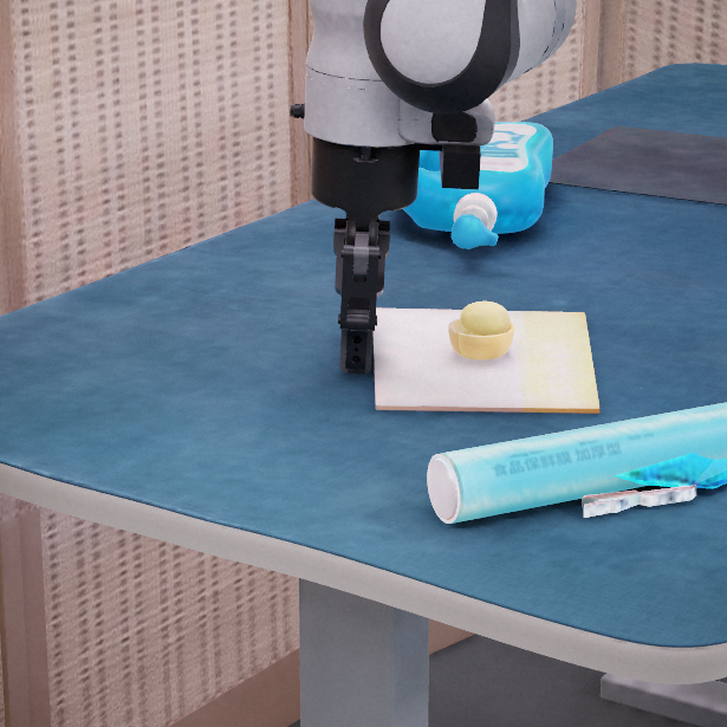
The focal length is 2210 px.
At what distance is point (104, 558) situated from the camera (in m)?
2.273

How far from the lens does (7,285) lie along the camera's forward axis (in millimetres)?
2074

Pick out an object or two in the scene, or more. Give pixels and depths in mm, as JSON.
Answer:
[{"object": "light blue tube", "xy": [694, 440], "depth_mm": 1350}, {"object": "hollow yellow hemisphere", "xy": [481, 351], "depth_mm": 1563}, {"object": "dark grey sheet", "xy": [713, 158], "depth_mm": 2141}]

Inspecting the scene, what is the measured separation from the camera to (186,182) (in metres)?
2.266

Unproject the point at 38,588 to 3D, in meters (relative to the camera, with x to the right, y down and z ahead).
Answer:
(-0.322, 0.222, 2.191)

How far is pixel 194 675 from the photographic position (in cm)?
243.7

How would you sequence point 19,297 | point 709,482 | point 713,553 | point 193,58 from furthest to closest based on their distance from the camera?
point 193,58 > point 19,297 > point 709,482 > point 713,553

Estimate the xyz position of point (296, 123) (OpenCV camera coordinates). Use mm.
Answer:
(-73, -260, 2395)

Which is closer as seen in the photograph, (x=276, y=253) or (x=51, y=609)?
(x=276, y=253)

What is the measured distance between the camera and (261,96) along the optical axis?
234.3cm

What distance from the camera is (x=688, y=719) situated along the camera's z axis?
102.50 inches

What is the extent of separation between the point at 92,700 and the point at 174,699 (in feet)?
0.453

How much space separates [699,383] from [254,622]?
1073 mm

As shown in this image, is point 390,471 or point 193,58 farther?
point 193,58

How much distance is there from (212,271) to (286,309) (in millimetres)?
120

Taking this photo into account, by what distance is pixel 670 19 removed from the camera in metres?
2.689

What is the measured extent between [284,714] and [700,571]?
55.30 inches

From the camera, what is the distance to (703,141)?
87.00 inches
